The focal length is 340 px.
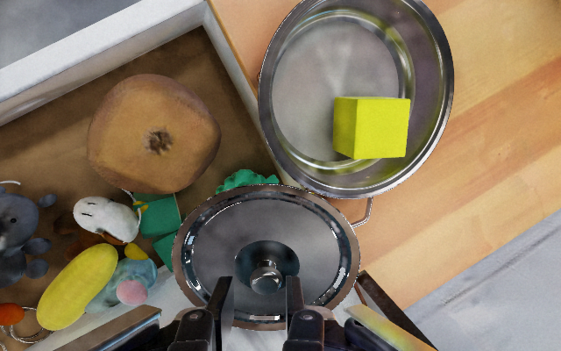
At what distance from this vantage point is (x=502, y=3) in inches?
7.77

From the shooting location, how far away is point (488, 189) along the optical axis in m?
0.231

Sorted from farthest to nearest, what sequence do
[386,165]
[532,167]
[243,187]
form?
[532,167], [386,165], [243,187]

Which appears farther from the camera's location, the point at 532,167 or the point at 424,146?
the point at 532,167

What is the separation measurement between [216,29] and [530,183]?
237 mm

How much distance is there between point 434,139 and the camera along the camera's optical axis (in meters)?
0.174

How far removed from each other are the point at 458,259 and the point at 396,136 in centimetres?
12.7

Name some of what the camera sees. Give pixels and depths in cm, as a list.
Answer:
- pale blue plush toy (138,280): 23.8 cm
- brown round plush toy (148,128): 19.6 cm
- yellow corn toy (76,283): 23.7 cm
- yellow cube (363,127): 16.2 cm

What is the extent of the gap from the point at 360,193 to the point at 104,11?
0.670 metres

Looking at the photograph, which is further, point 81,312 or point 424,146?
point 81,312

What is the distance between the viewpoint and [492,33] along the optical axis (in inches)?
7.90

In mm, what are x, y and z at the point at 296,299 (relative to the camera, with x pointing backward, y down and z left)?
(-141, 52, -7)

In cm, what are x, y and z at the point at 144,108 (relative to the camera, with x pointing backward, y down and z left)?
(-19.1, -3.8, 7.7)

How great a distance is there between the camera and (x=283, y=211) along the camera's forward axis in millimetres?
168

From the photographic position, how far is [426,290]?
0.240 m

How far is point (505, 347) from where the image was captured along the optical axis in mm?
189

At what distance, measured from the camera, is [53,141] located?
238mm

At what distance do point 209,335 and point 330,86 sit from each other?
0.133 m
